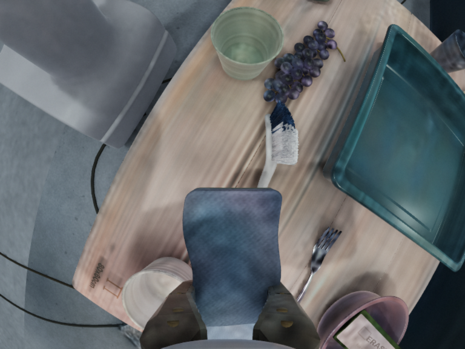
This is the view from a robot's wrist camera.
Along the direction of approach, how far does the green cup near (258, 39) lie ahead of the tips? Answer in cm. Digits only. 10
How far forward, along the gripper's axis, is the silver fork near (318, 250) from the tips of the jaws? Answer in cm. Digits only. 13
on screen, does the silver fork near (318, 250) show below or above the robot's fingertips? above
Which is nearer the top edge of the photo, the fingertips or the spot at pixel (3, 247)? the spot at pixel (3, 247)
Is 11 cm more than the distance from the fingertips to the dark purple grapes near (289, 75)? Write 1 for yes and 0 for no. 0
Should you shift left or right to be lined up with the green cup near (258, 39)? right
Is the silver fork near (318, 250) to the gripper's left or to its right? right
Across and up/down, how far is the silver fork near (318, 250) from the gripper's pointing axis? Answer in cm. right: 13, down: 1
